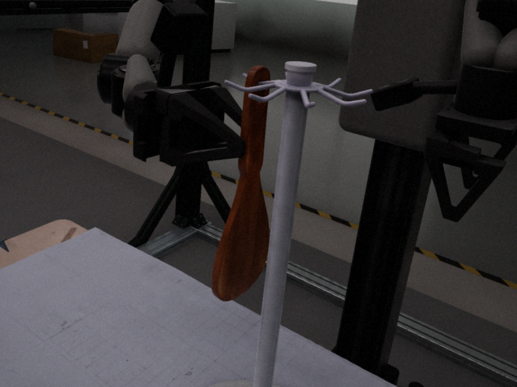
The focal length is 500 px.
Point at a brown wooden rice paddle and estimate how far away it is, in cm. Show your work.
Location: (246, 223)
Opposite edges: (233, 299), (267, 107)
Apparent size = √((267 - 233)² + (299 - 107)²) = 195 px
Actual size ≈ 18.6 cm
Distance from the camera = focal length · actual size / apparent size = 500 · 18.6 / 195 = 47.7 cm
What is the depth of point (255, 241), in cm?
47.3
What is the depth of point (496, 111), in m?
0.46
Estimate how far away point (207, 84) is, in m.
0.51
